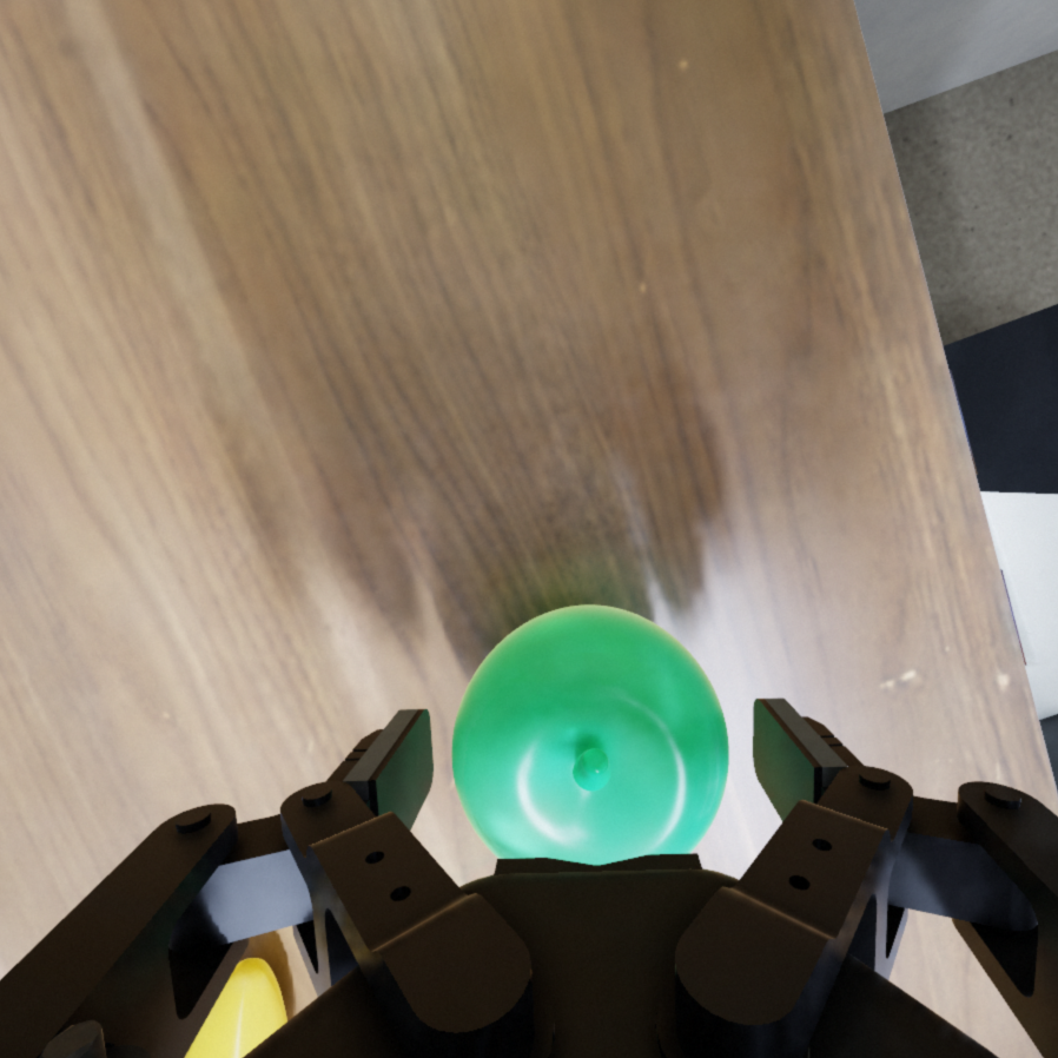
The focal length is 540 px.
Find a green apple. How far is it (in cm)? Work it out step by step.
Location: (579, 735)
Endpoints: (453, 734), (728, 734)
Apparent size = 728 - 453 = 275 px
Real size ≈ 6.3 cm
Distance from the camera = focal length · real size / apparent size = 540 · 6.3 / 275 = 12.4 cm
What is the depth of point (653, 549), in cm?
18.3
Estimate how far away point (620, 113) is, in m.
0.166
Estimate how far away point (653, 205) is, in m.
0.170
